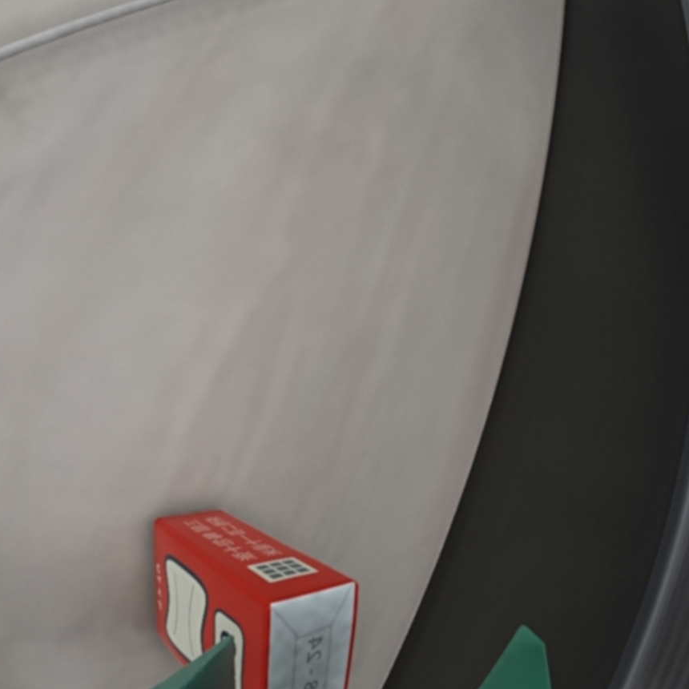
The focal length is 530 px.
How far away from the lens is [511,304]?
289 millimetres

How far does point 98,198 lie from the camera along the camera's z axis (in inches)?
6.16

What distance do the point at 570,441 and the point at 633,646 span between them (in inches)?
3.89

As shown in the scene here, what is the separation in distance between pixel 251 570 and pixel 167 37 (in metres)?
0.183

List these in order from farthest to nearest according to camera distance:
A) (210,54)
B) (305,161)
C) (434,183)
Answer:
(434,183), (305,161), (210,54)

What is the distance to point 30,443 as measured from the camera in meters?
0.144

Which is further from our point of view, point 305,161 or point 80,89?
point 305,161

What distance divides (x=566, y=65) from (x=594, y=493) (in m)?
0.307

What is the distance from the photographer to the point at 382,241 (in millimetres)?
230

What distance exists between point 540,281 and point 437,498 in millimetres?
132

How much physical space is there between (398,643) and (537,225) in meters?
0.248

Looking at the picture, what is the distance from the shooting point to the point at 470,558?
24.3cm

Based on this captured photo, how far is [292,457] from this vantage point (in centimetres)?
20.2

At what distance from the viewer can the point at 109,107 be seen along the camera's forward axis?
157mm

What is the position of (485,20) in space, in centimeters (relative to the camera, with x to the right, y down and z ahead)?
(9.5, -20.4, 29.0)

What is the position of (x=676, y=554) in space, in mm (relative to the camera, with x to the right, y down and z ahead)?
(134, 84, 174)

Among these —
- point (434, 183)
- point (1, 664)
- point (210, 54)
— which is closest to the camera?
point (1, 664)

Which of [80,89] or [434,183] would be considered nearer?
[80,89]

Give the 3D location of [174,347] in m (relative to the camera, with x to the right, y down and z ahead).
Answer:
(-0.057, 0.001, 0.174)

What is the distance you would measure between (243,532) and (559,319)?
19.5 centimetres

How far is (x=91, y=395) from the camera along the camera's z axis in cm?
15.6

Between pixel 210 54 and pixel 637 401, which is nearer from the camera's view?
pixel 210 54

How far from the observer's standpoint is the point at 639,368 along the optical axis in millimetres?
219
